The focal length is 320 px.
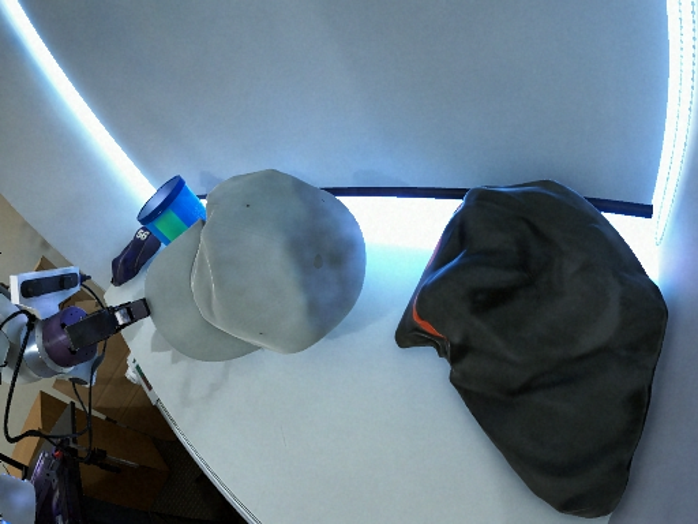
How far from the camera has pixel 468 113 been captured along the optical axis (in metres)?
0.28

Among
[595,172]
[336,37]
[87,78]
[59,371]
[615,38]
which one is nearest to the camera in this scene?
[615,38]

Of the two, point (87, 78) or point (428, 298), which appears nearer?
point (428, 298)

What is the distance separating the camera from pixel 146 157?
2.474 ft

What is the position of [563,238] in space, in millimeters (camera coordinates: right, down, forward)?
(177, -20, 226)

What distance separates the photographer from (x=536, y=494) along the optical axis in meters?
0.18

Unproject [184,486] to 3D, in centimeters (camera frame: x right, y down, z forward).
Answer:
(-77.2, 105.4, 113.2)

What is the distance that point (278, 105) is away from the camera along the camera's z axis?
39.3 centimetres

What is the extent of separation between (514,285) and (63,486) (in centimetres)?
96.7

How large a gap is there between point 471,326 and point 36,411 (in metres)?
1.64

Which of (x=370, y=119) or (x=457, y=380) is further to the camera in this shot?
(x=370, y=119)

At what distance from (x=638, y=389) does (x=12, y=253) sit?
220.5 cm

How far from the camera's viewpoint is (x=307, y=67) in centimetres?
32.2

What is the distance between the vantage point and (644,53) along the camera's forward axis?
0.448 ft

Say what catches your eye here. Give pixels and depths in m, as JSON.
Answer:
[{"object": "navy baseball cap", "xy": [134, 262], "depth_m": 0.767}, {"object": "grey cap", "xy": [310, 270], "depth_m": 0.262}, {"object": "blue cylinder", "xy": [169, 191], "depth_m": 0.339}]

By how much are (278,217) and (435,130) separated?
19.2 cm

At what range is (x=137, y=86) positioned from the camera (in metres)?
0.50

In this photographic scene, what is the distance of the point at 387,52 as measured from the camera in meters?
0.27
